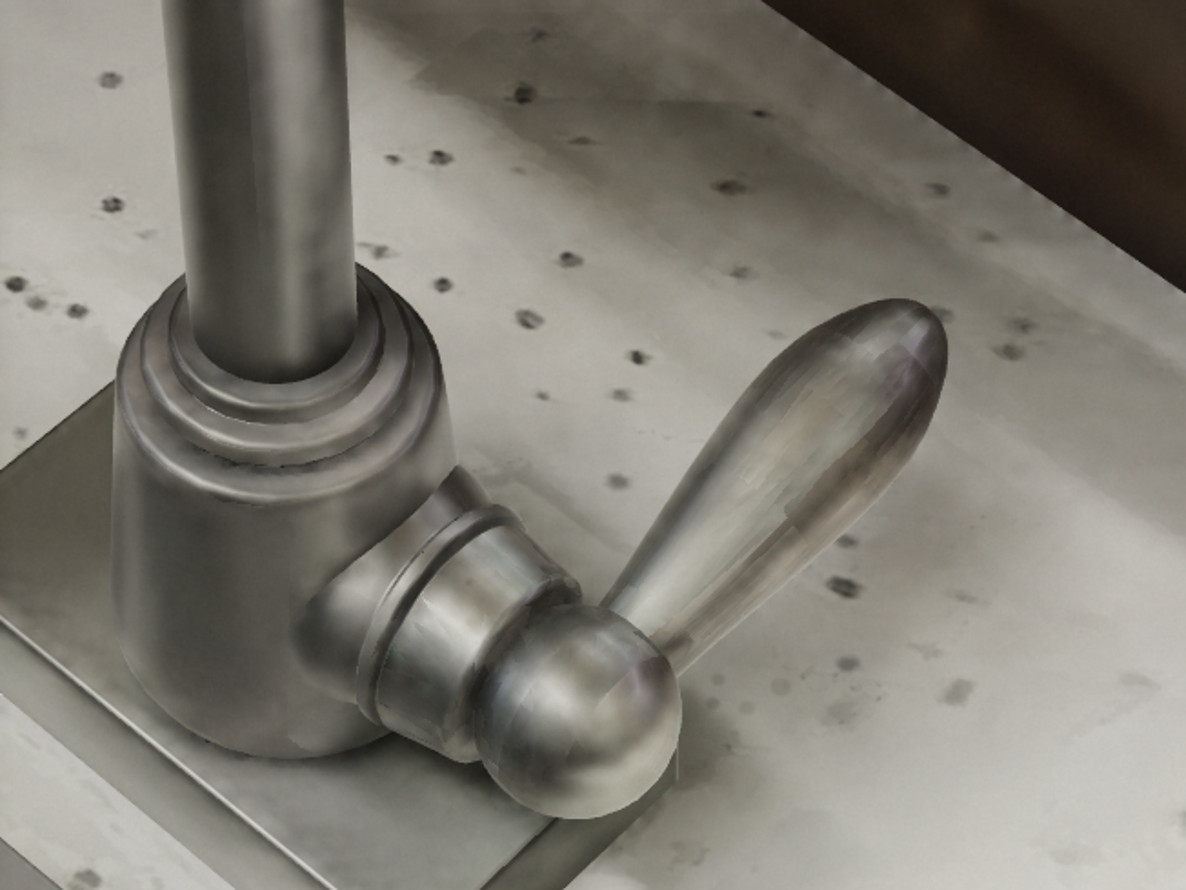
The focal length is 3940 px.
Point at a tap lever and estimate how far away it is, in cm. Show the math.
Pixel: (781, 477)
Edges: (479, 760), (827, 320)
Apparent size = sqrt((827 - 479)^2 + (760 - 320)^2) = 561 px
Real size: about 6.9 cm
Distance = focal length * real size / apparent size = 3940 * 6.9 / 561 = 48.5 cm
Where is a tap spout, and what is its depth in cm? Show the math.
Pixel: (302, 310)
Edges: (178, 193), (350, 186)
Apparent size = sqrt((350 - 178)^2 + (193 - 186)^2) = 172 px
Real size: about 1.9 cm
Distance = focal length * real size / apparent size = 3940 * 1.9 / 172 = 43.5 cm
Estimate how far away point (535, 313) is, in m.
0.552
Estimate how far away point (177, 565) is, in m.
0.460
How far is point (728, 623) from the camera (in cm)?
47.1
